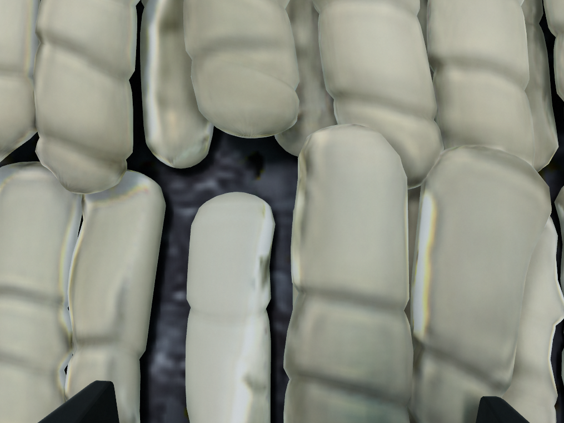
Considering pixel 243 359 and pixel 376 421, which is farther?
pixel 243 359

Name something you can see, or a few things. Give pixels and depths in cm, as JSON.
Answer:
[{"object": "dough roll", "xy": [332, 318], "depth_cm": 12.2}]

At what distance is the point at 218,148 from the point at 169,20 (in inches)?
1.25

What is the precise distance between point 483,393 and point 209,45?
0.083 m

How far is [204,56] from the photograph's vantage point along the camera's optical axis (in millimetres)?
135

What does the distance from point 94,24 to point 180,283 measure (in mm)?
61

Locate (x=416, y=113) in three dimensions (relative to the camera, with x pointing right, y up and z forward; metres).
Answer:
(0.026, 0.019, 0.132)

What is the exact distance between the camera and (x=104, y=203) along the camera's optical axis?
14.7cm

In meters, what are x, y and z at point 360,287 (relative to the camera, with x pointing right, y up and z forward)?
(0.014, -0.014, 0.122)

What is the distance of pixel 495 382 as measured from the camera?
4.84 inches

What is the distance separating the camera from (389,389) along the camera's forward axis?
12.1cm

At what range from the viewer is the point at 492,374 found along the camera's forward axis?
0.401ft

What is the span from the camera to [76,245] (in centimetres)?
15.0

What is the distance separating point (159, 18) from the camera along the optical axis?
0.155m

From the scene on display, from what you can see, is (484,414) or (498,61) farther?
(498,61)

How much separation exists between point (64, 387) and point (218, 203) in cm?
5.2

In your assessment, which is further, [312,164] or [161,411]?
[161,411]

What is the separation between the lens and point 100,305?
0.470 ft
